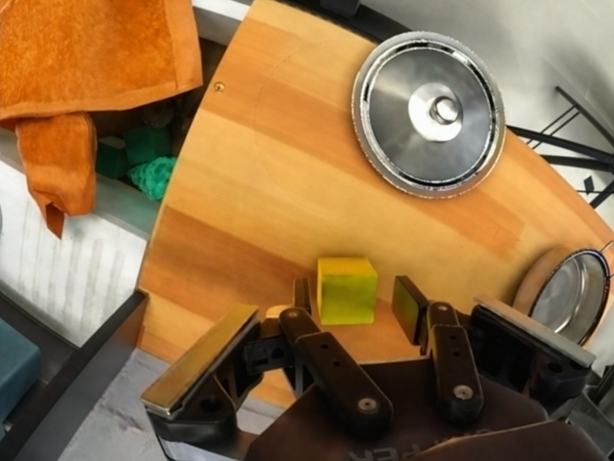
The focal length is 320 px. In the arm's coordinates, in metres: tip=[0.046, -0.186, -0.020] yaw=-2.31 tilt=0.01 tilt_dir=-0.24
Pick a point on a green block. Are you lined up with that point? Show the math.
Green block: pixel (144, 147)
Spot straight below the gripper: (345, 273)
Offset right in the picture ≈ -0.156 m
Offset up in the picture ≈ 0.082 m
Picture right, in the arm's axes = (cos(yaw), sin(yaw)) = (cos(-2.31), sin(-2.31)) = (-0.674, -0.739)
Picture up, in the arm's axes = (-sin(yaw), cos(yaw)) = (0.739, -0.674)
Move = offset right × picture right + offset up × picture up = -0.156 × (-0.674, -0.739) + 0.082 × (0.739, -0.674) = (0.166, 0.060) m
Target = tip + move = (0.046, -0.186) + (0.166, 0.060) = (0.212, -0.126) m
Length of the move = √(0.166² + 0.060²) = 0.177 m
Lined up (within 0.02 m)? 0.177 ≥ 0.02, so no
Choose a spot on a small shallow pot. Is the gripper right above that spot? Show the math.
Small shallow pot: pixel (548, 289)
Spot straight below the gripper: (345, 273)
Offset right in the picture ≈ 0.168 m
Offset up in the picture ≈ -0.020 m
Picture right, in the arm's axes = (cos(yaw), sin(yaw)) = (cos(-2.31), sin(-2.31)) = (-0.674, -0.739)
Picture up, in the arm's axes = (-sin(yaw), cos(yaw)) = (0.739, -0.674)
Move = offset right × picture right + offset up × picture up = 0.168 × (-0.674, -0.739) + (-0.020) × (0.739, -0.674) = (-0.128, -0.111) m
Target = tip + move = (0.046, -0.186) + (-0.128, -0.111) = (-0.082, -0.297) m
Length of the move = √((-0.128)² + (-0.111)²) = 0.169 m
Lined up (within 0.02 m)? 0.169 ≥ 0.02, so no
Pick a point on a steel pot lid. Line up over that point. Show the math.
Steel pot lid: pixel (424, 121)
Spot straight below the gripper: (345, 273)
Offset right in the picture ≈ 0.043 m
Offset up in the picture ≈ 0.091 m
Picture right, in the arm's axes = (cos(yaw), sin(yaw)) = (cos(-2.31), sin(-2.31)) = (-0.674, -0.739)
Picture up, in the arm's axes = (-sin(yaw), cos(yaw)) = (0.739, -0.674)
Move = offset right × picture right + offset up × picture up = 0.043 × (-0.674, -0.739) + 0.091 × (0.739, -0.674) = (0.038, -0.093) m
Target = tip + move = (0.046, -0.186) + (0.038, -0.093) = (0.084, -0.279) m
Length of the move = √(0.038² + (-0.093)²) = 0.100 m
Lined up to begin with (within 0.02 m)? 0.100 ≥ 0.02, so no
